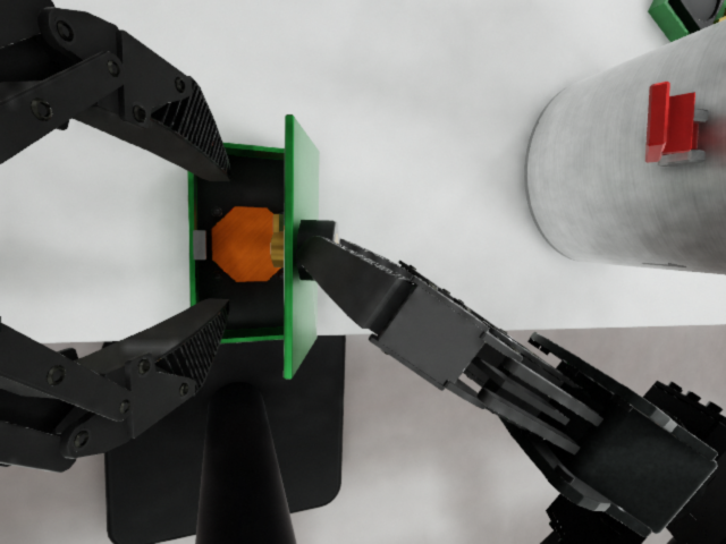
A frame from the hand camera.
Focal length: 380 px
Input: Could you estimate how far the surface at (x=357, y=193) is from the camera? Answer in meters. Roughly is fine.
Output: about 0.26 meters
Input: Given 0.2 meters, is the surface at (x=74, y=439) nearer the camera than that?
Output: yes
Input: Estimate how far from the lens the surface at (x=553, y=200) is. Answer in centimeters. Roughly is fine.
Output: about 29 centimeters
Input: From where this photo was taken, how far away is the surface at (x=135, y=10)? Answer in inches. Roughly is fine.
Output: about 8 inches
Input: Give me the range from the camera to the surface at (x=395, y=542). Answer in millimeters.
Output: about 1199 millimeters
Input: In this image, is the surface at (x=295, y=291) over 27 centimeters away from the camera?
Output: no
